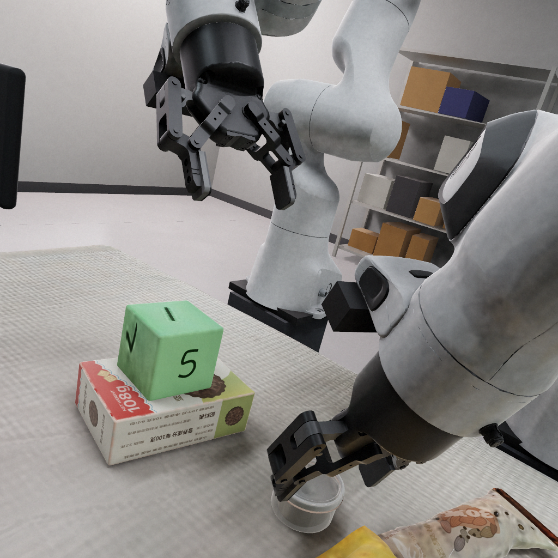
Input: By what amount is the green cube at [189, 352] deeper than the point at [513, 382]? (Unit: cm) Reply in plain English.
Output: The green cube at [189, 352] sits deeper in the scene than the point at [513, 382], by 21.5 centimetres.
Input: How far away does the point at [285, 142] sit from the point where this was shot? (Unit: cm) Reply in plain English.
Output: From the lens, the point at [285, 142] is about 49.2 centimetres away.
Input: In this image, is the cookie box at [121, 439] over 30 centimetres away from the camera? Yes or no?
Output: yes
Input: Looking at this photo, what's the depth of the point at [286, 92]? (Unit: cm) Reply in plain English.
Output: The image puts the point at [286, 92] at a depth of 81.7 centimetres.
